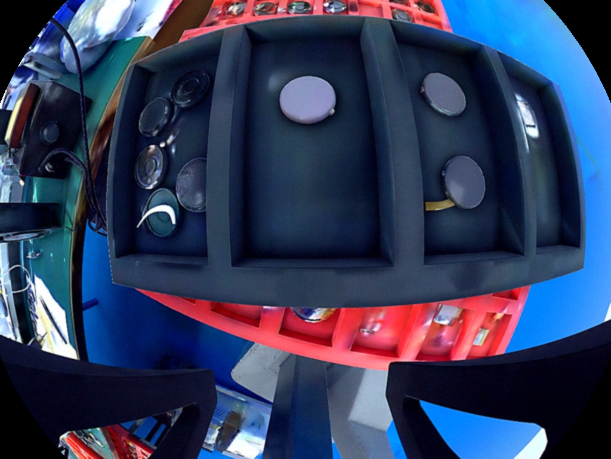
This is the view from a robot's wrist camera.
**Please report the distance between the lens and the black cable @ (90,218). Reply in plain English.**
About 22.3 centimetres from the camera.

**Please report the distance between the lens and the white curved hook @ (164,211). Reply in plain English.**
About 18.3 centimetres from the camera.

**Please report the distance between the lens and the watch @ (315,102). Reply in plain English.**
About 16.0 centimetres from the camera.

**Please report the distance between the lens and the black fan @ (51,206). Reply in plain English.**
About 17.7 centimetres from the camera.

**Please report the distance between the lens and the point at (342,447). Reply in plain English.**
About 42.6 centimetres from the camera.

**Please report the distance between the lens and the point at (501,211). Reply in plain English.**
About 15.9 centimetres from the camera.

